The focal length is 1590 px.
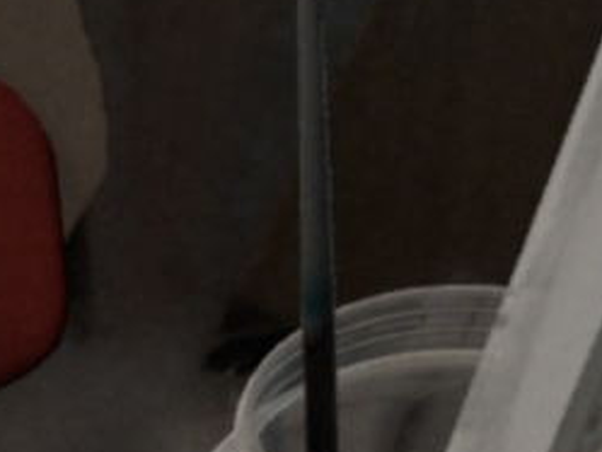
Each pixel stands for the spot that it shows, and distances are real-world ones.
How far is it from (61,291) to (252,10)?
0.201 metres

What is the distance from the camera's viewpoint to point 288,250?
0.692m

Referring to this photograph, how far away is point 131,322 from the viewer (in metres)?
0.819

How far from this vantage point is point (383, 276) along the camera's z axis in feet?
2.124

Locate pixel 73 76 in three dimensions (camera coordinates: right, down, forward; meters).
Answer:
(-0.111, -0.073, 0.785)

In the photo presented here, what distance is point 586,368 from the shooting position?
11.86 inches

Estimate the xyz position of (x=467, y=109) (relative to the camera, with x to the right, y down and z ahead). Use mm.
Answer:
(61, -42, 577)

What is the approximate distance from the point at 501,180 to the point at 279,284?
0.160 meters

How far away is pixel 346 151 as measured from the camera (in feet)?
2.097

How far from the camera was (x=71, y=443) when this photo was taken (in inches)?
36.09

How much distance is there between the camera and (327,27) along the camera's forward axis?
62.4 cm

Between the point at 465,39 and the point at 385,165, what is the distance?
7.6cm

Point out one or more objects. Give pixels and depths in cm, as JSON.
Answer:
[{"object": "thin black paintbrush", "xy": [322, 450], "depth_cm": 30.6}]

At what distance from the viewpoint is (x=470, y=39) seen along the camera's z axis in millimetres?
565

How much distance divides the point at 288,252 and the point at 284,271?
12mm
